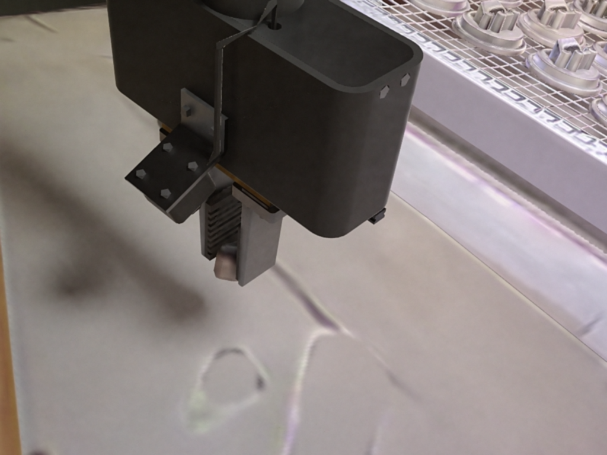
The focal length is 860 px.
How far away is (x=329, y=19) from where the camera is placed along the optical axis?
0.32 m

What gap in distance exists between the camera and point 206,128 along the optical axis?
0.36m

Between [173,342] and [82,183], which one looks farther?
[82,183]

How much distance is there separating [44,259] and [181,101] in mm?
187

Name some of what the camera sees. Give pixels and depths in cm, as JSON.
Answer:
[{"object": "white wire tray", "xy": [469, 115], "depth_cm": 67.6}, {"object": "white disc", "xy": [564, 60], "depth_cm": 69.8}]

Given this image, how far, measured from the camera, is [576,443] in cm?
47.3

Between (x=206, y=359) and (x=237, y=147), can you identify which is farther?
(x=206, y=359)

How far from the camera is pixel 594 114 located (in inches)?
26.13

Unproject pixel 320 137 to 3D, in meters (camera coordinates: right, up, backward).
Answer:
(0.006, 0.033, -0.310)

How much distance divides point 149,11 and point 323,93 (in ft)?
0.32

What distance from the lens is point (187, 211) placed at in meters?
0.36

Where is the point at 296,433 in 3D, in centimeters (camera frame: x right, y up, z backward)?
(-0.3, -10.5, -43.7)

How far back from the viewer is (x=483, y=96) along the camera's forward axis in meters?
0.66

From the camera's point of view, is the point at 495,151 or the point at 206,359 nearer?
the point at 206,359

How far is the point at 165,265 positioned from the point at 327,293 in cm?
10.0

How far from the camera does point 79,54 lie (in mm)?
701

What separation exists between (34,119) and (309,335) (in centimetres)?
26.7

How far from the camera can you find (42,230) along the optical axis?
52.0cm
